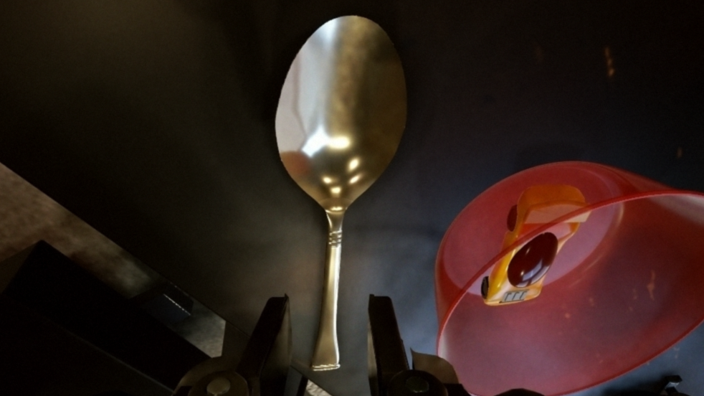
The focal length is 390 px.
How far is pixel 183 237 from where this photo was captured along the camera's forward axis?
0.163 m

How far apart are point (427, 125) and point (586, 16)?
63 mm

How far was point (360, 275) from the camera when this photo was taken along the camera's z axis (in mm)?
191

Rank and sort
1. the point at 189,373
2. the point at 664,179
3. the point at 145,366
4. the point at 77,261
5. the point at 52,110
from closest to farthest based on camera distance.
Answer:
the point at 189,373
the point at 52,110
the point at 664,179
the point at 145,366
the point at 77,261

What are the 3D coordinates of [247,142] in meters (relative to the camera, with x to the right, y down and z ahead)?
(-0.038, -0.020, 0.142)

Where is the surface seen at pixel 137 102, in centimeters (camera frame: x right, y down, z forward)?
(-7.0, -3.1, 12.8)

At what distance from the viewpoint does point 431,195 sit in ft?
0.552

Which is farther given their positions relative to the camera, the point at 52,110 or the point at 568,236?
the point at 568,236

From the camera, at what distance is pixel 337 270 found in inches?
6.57

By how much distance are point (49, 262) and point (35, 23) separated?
55.6cm

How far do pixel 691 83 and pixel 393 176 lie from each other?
4.78 inches

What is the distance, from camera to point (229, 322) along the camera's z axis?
0.198 metres

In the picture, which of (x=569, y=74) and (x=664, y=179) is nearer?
(x=569, y=74)

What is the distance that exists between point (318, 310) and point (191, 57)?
5.25 inches

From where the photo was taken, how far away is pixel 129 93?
126 millimetres

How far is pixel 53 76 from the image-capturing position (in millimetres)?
120

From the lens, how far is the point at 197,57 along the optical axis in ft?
0.403
